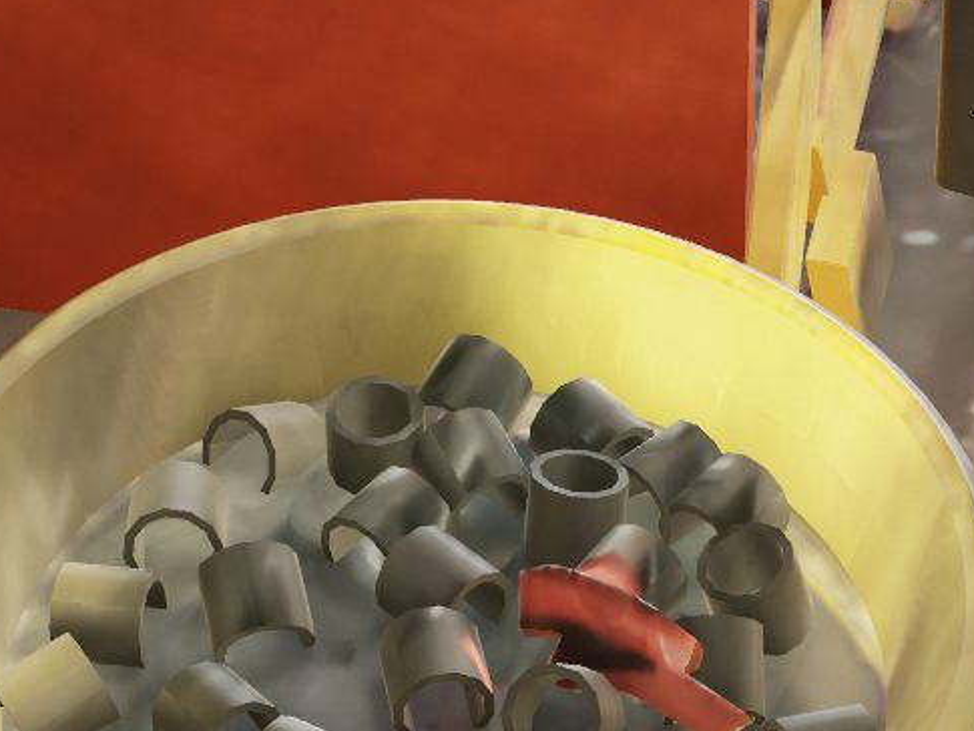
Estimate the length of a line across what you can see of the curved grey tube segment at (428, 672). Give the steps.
Physical size: about 3.7 cm
Edges: (383, 683), (485, 659)
Size in pixels = sqrt((485 - 383)^2 + (683 - 659)^2) = 105 px
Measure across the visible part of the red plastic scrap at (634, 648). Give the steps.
Physical size: about 3.3 cm
Edges: (615, 688), (655, 608)
Size in pixels = sqrt((655 - 615)^2 + (688 - 608)^2) = 89 px
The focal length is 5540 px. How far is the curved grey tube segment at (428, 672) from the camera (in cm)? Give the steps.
Depth = focal length * physical size / size in pixels = 5540 * 3.7 / 105 = 195.2 cm
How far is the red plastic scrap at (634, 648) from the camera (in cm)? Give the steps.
Depth = focal length * physical size / size in pixels = 5540 * 3.3 / 89 = 205.4 cm
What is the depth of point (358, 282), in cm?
213.4
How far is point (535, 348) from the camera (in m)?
2.15
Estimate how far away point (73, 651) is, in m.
1.99
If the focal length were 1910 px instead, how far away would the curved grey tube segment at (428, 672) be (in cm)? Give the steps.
Depth = focal length * physical size / size in pixels = 1910 * 3.7 / 105 = 67.3 cm
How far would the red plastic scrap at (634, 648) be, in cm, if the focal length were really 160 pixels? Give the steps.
Depth = focal length * physical size / size in pixels = 160 * 3.3 / 89 = 5.9 cm
